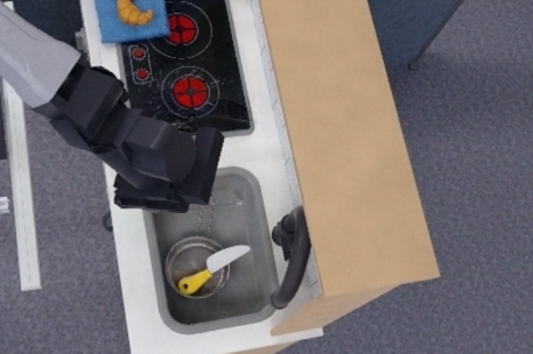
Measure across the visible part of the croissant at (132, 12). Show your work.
Actual span ≈ 5.9 cm
Edge pixels: (117, 0), (146, 23)
Span in pixels = √((146 - 117)² + (23 - 0)²) = 37 px
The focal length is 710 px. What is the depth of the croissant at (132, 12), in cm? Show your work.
Depth = focal length × actual span / span in pixels = 710 × 5.9 / 37 = 113.2 cm
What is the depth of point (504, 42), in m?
2.091
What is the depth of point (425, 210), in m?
1.869
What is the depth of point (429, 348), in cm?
175.4
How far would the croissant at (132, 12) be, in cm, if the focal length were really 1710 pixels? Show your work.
Depth = focal length × actual span / span in pixels = 1710 × 5.9 / 37 = 272.7 cm
